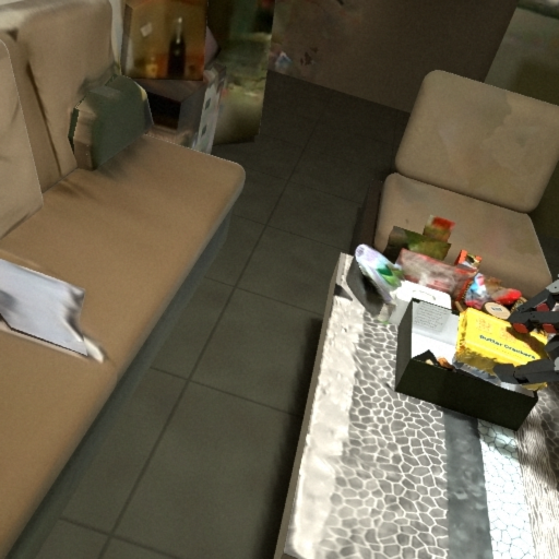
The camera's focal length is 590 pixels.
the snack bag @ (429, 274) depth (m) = 1.80
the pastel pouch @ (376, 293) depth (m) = 1.78
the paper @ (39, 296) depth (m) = 1.47
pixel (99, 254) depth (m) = 1.71
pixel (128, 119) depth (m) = 2.22
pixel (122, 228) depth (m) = 1.85
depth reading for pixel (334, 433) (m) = 1.37
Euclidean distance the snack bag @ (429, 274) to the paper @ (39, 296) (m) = 1.11
